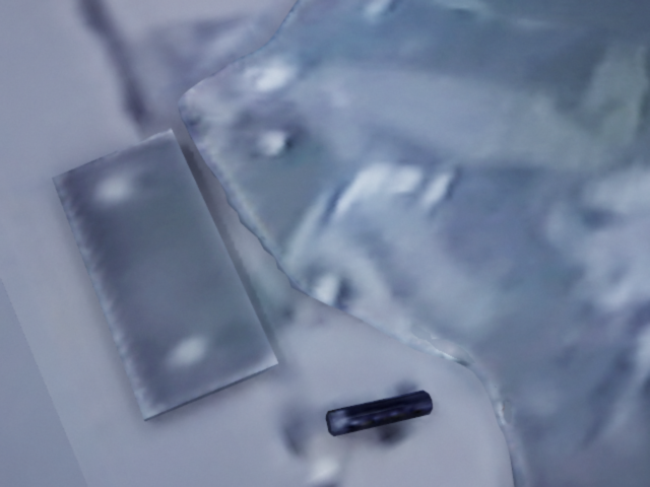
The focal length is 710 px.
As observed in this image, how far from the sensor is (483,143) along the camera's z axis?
0.18 meters

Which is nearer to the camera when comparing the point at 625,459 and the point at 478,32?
the point at 625,459

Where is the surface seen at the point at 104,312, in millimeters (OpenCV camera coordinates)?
(-47, 15, 152)

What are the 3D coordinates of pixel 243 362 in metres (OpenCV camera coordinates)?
(-0.018, 0.026, 0.153)

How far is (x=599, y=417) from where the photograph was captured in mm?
166

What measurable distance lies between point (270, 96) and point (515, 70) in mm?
68

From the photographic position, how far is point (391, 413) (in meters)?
0.16

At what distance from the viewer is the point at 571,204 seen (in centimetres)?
18.2

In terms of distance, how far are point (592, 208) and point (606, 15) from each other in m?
0.06

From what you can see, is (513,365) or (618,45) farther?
(618,45)

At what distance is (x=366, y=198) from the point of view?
0.574ft

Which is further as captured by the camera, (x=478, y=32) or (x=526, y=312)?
(x=478, y=32)

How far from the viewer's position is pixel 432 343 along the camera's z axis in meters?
0.17

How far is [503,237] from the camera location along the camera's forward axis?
0.580ft

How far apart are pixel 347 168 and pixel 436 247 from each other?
1.14 inches

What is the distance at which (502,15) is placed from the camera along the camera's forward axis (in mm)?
201

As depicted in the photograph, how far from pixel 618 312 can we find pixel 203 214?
0.10 metres
